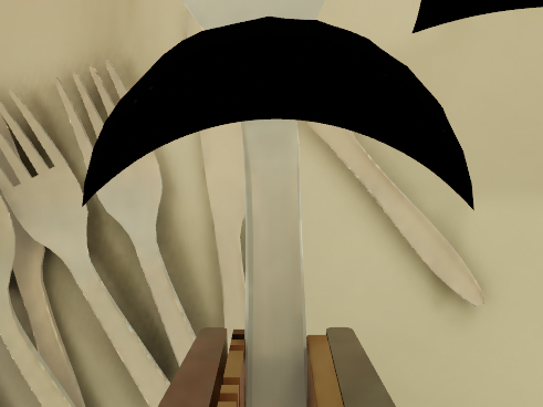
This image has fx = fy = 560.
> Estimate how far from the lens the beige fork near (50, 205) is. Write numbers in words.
one hundred ninety-eight millimetres
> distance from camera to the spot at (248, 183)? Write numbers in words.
seventy-two millimetres
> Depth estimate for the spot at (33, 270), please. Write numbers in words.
two hundred two millimetres
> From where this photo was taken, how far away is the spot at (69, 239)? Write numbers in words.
one hundred ninety-five millimetres
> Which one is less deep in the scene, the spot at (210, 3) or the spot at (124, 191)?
the spot at (210, 3)
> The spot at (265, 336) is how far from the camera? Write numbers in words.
seventy-eight millimetres
